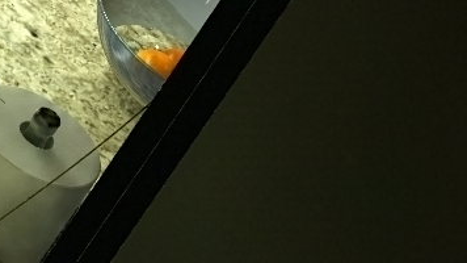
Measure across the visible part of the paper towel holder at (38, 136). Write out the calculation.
Physical size ≈ 4.2 cm
Opposite edges: (31, 143), (52, 110)
Apparent size = √((52 − 31)² + (143 − 110)²) = 39 px
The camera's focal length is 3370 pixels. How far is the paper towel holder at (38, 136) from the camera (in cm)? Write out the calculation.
Depth = focal length × physical size / apparent size = 3370 × 4.2 / 39 = 362.9 cm
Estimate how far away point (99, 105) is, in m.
4.298
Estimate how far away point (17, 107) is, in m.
3.607
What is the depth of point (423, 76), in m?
3.217
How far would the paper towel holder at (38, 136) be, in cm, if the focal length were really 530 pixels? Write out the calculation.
Depth = focal length × physical size / apparent size = 530 × 4.2 / 39 = 57.1 cm
